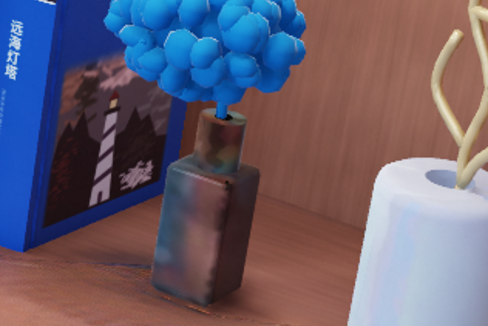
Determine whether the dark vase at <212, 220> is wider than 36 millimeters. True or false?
True
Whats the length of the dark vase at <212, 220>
104 millimeters
